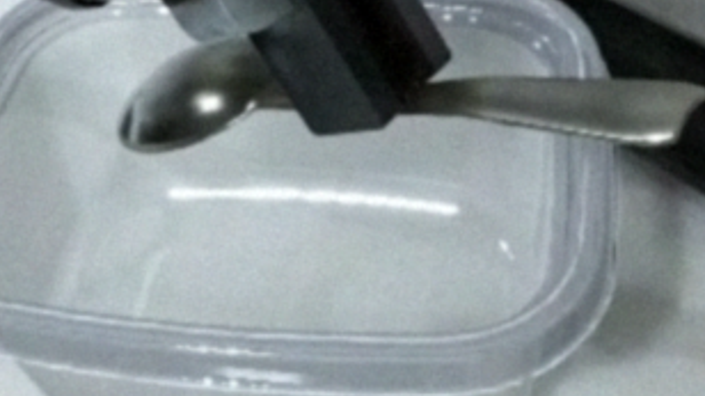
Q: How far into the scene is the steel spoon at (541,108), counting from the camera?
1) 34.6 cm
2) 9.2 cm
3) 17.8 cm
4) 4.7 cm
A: 3
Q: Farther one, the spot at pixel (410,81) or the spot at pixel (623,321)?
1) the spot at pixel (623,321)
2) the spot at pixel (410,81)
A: 1
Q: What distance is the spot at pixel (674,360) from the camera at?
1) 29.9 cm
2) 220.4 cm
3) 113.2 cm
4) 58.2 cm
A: 1
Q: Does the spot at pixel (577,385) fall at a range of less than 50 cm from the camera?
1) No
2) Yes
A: 2
